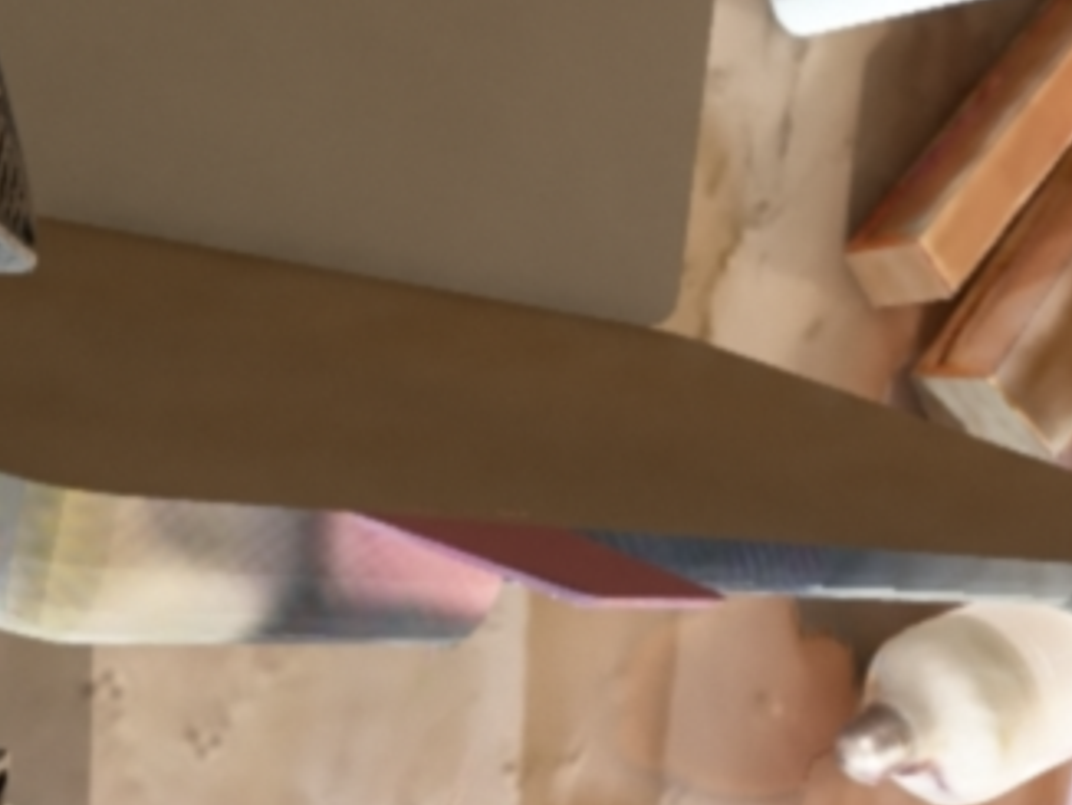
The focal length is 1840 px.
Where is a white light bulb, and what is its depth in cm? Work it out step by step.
Location: (1037, 675)
Edges: (928, 621), (1011, 788)
Apparent span = sqrt((1011 - 928)^2 + (788 - 621)^2) = 186 px
Physical span: about 7.2 cm
Distance = focal length * physical span / apparent span = 1840 * 7.2 / 186 = 71.2 cm
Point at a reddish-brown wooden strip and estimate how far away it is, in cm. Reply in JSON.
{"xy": [1067, 31], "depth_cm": 77.3}
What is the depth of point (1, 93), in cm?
17.6
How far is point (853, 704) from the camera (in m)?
0.748
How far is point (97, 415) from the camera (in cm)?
22.9
